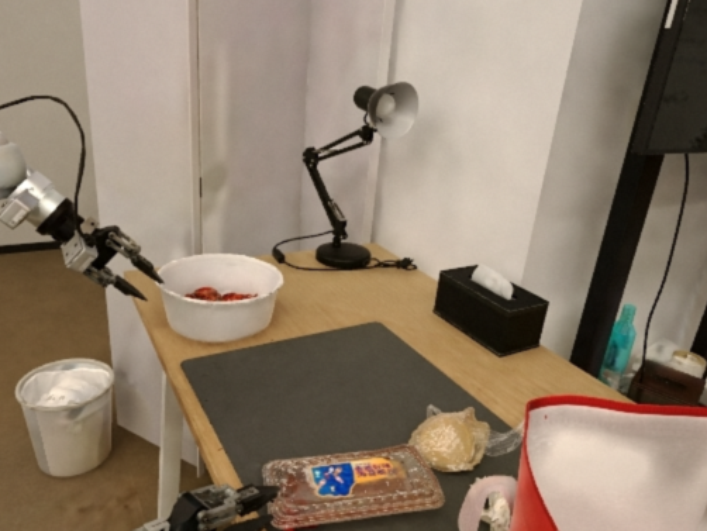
Q: Estimate the true distance between the black desk lamp seen at (383,107) and point (575,155). I need it in cm.
A: 39.9 centimeters
Q: Estimate the true distance between the black tissue box seen at (469,300) and point (533,219). I need it in cm.
A: 20.3 centimeters
Q: Estimate the true distance between point (151,158) and the white round bowl seen at (234,278). I need it in cm.
A: 47.8 centimeters
Q: Estimate the true distance between the tied clear plastic bag seen at (455,450) and the clear plastic takeout box seen at (311,486). I need it in cm.
A: 20.0 centimeters
Q: Estimate the true distance between point (180,372) and the white trash bin seen at (55,416). I need it in cm.
A: 86.5 centimeters
Q: Estimate the true distance between point (630,244) and point (65,242). I need it in cm.
A: 100.8 centimeters
Q: Tell me the distance from the viewpoint to the white trash bin seen at (55,416). I need it in cm.
A: 151.3 centimeters
